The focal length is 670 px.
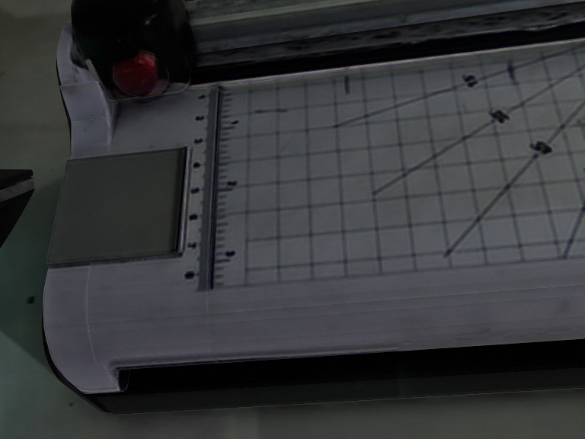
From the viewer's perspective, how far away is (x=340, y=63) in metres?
0.237

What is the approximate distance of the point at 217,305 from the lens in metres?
0.202

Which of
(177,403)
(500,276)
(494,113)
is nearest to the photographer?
(500,276)

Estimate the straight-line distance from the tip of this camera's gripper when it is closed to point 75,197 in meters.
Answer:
0.075

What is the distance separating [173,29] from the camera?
22.6cm

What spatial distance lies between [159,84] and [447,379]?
0.138 m

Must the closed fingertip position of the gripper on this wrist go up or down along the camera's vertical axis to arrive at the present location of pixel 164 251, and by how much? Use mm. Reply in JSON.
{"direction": "down", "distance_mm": 45}

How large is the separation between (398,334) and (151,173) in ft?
0.318

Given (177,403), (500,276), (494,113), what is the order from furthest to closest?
(177,403)
(494,113)
(500,276)

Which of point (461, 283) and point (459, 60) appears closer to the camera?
point (461, 283)

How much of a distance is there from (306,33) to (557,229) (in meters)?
0.106

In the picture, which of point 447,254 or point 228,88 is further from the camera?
point 228,88

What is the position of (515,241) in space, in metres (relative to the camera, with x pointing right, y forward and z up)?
(0.064, 0.194, -0.006)

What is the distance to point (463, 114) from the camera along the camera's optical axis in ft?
0.721

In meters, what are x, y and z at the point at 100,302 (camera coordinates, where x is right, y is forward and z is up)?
(-0.059, 0.207, -0.026)

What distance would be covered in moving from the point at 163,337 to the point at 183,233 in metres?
0.033

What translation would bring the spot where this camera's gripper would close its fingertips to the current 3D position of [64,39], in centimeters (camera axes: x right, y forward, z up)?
(-0.6, 8.2, 2.9)

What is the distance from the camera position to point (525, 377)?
218 mm

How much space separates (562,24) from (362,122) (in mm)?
75

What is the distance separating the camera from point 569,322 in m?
0.189

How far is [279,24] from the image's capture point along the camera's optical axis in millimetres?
232

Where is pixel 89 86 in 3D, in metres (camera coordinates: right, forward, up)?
(-0.071, 0.235, 0.047)

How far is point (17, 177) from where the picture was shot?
15.2 cm

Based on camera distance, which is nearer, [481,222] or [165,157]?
[481,222]

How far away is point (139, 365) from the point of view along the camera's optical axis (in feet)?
0.690
